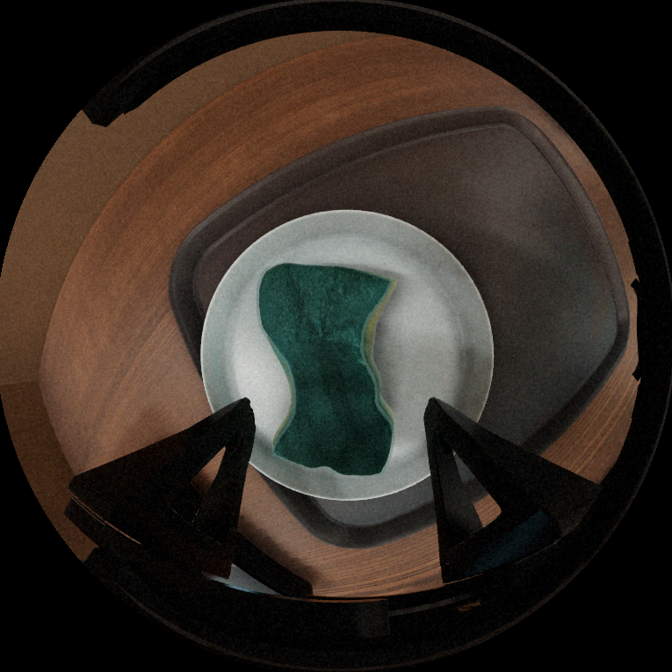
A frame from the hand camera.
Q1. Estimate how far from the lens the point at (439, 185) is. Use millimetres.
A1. 142 mm

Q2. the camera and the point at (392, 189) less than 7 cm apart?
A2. No

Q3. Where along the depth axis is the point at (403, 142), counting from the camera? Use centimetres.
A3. 14.1 cm

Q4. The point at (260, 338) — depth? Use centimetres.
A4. 15.1 cm

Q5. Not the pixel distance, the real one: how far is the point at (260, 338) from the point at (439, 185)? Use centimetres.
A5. 17.5 cm

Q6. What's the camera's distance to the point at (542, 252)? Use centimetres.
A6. 13.6 cm

